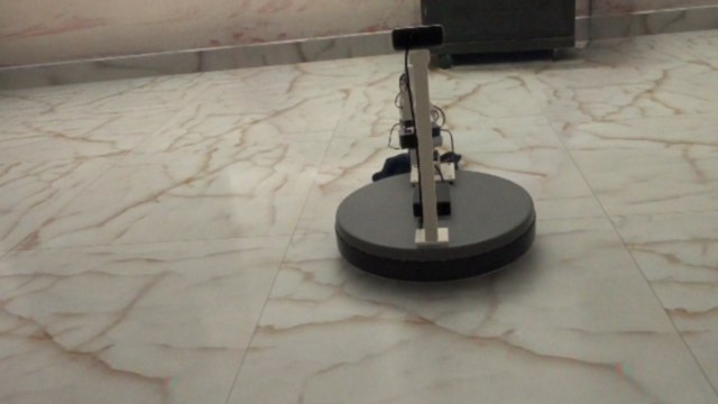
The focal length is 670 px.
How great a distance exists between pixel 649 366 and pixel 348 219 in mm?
531

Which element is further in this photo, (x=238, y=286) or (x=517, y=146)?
(x=517, y=146)

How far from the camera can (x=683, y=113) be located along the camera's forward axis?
69.79 inches

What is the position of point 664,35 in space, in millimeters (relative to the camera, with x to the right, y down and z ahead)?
(1233, -672, 2722)

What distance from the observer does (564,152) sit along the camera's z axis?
5.252 ft

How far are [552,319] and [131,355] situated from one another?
61.8cm

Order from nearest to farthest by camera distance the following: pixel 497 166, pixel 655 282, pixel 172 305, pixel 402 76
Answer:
pixel 655 282 → pixel 172 305 → pixel 402 76 → pixel 497 166

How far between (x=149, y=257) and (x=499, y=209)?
668mm

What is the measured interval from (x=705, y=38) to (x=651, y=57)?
370 millimetres

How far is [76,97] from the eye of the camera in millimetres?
2797

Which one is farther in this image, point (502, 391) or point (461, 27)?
point (461, 27)

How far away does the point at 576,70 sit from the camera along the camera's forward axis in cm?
233.6

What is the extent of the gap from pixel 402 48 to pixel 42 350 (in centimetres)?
70.8

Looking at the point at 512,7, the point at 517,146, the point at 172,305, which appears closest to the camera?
the point at 172,305

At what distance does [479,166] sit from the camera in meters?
1.570

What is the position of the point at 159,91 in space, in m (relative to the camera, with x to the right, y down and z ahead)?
(-0.805, -0.447, 2.729)

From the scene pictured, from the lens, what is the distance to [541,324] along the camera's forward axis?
962mm

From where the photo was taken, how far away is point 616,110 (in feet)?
6.104

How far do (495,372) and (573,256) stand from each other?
1.125ft

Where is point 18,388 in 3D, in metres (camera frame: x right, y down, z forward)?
(-0.479, 0.263, 0.950)

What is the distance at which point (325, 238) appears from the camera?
129.8 cm

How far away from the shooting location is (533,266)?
1.117m

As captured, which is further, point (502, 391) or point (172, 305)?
point (172, 305)
